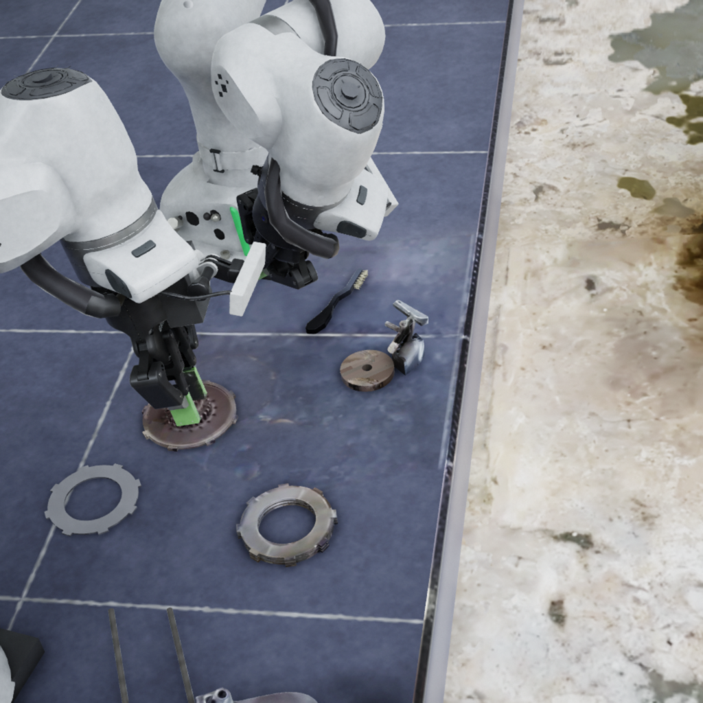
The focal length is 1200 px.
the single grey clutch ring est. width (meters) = 0.1
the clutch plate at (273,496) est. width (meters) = 0.1
